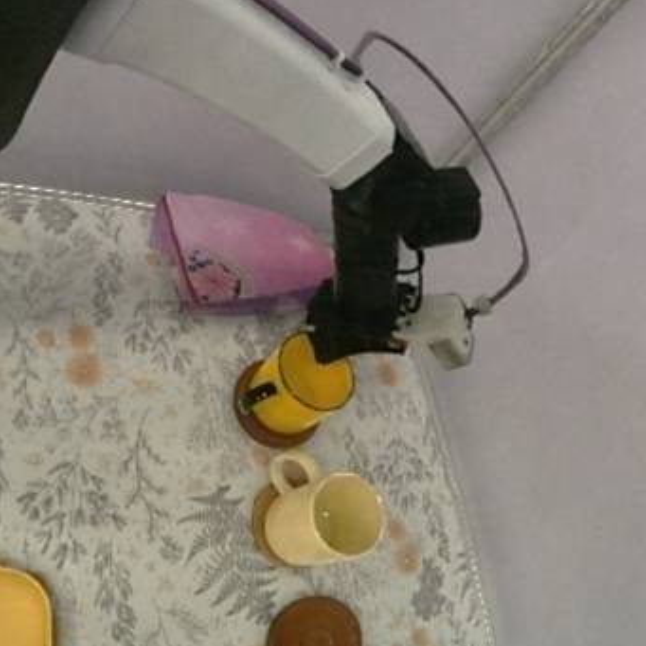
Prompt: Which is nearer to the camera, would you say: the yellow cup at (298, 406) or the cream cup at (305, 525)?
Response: Going with the cream cup.

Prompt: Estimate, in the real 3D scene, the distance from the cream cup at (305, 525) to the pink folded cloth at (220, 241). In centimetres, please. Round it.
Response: approx 35 cm

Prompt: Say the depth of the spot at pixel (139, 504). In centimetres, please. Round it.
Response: About 37 cm.

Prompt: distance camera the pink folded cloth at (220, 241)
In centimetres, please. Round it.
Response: Roughly 53 cm.

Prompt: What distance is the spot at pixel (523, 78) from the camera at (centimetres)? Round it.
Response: About 53 cm from the camera.

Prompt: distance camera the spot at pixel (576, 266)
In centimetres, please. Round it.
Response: 49 cm, roughly.

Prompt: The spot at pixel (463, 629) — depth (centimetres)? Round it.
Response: Approximately 47 cm.

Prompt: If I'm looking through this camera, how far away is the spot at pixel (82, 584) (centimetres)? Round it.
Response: The camera is 30 cm from the spot at pixel (82, 584).

